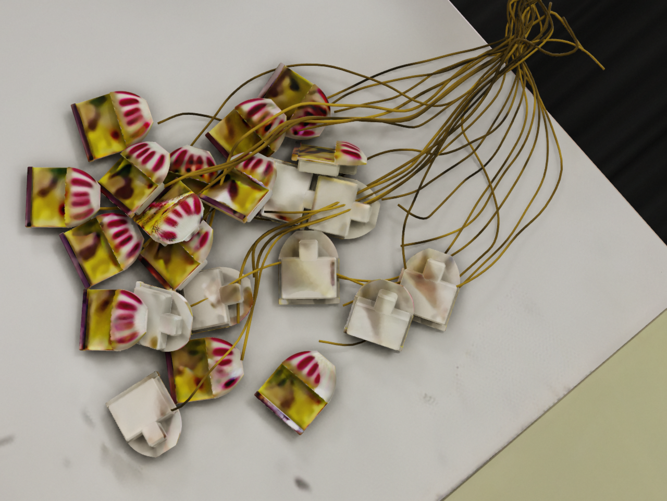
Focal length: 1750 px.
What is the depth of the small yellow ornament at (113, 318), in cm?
100.4
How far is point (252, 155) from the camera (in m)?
0.988
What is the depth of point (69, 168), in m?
1.001
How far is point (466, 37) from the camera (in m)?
1.030
